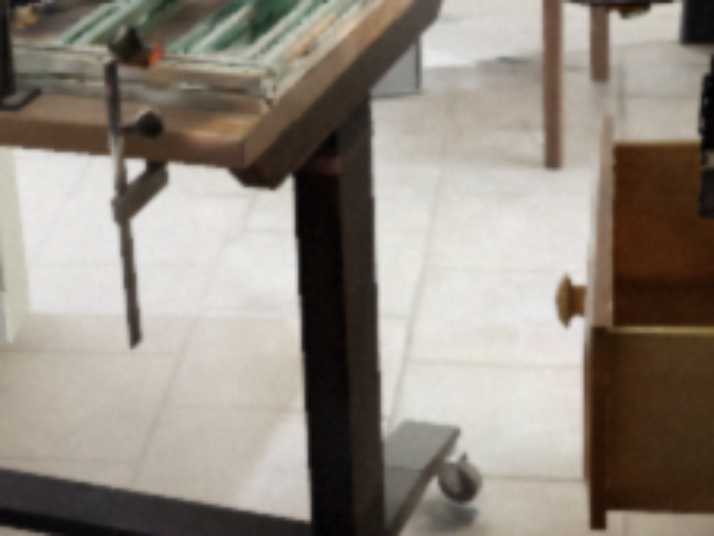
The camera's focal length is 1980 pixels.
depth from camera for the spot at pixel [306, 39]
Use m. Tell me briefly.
1.81 meters.
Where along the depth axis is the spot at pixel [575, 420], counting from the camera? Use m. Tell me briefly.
About 2.71 meters.
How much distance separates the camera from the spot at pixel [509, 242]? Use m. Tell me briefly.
Approximately 3.24 meters.
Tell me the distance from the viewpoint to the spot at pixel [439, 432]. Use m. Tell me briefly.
2.47 meters.
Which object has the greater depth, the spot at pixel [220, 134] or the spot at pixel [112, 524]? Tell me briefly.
The spot at pixel [112, 524] is further away.
